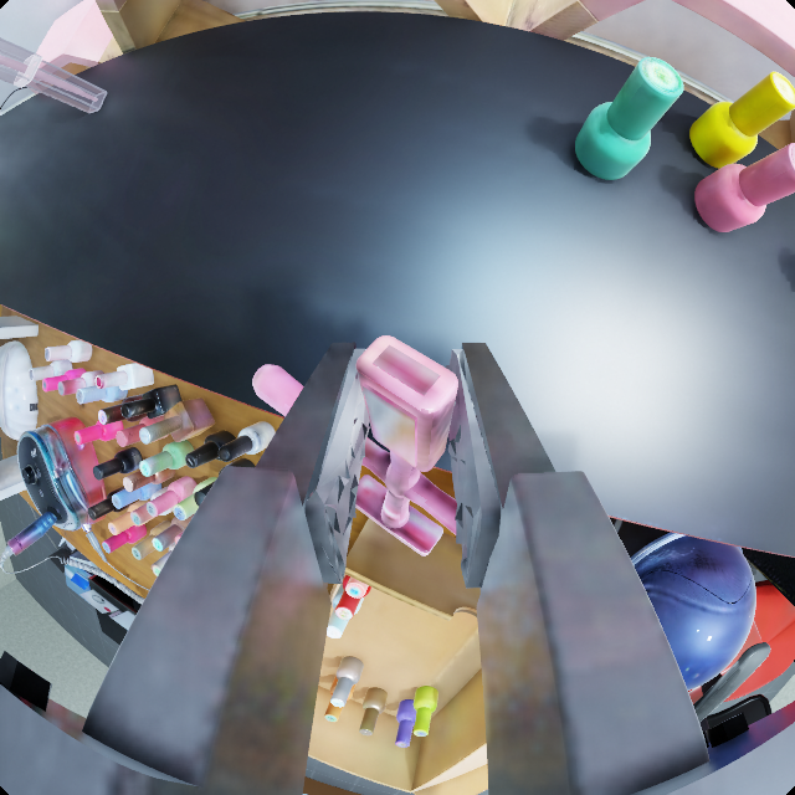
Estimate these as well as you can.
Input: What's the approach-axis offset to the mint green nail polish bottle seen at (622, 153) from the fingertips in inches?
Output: 4
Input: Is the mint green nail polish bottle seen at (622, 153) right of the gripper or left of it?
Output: right
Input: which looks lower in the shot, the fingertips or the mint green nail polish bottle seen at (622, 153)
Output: the fingertips
